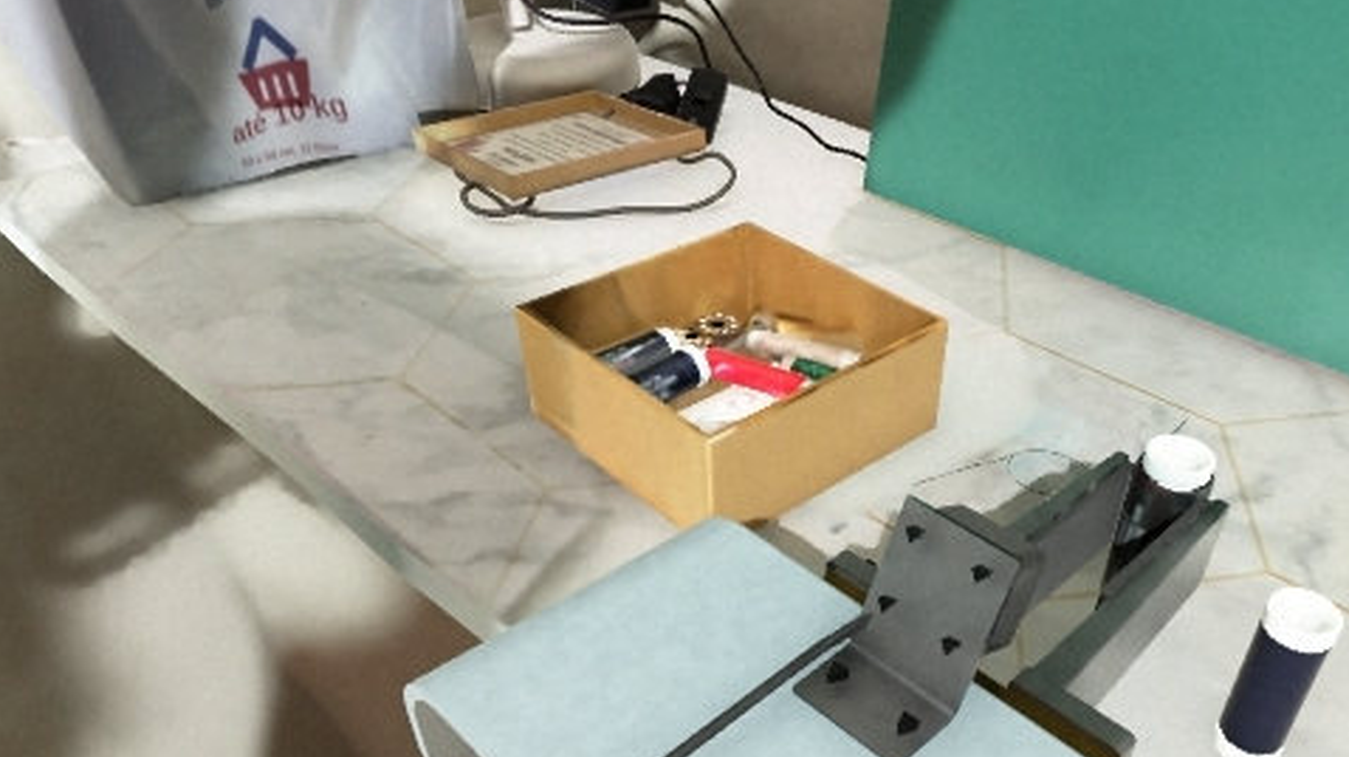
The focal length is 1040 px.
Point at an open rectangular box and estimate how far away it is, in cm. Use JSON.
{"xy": [616, 433], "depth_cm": 39.3}
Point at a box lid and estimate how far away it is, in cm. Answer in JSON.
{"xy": [509, 162], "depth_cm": 62.9}
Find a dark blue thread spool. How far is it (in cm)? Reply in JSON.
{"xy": [1296, 639], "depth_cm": 27.4}
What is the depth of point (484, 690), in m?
0.206
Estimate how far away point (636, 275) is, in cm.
44.3
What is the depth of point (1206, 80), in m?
0.474
